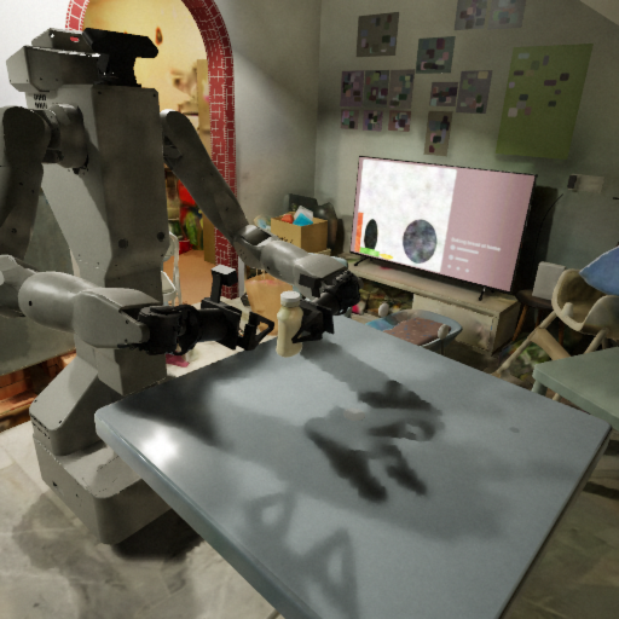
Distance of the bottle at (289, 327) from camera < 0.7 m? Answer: No
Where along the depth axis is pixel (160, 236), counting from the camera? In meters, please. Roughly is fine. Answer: The depth is 1.4 m.
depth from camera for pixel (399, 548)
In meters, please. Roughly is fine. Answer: Approximately 0.7 m.
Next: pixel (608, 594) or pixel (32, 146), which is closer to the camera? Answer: Pixel (32, 146).
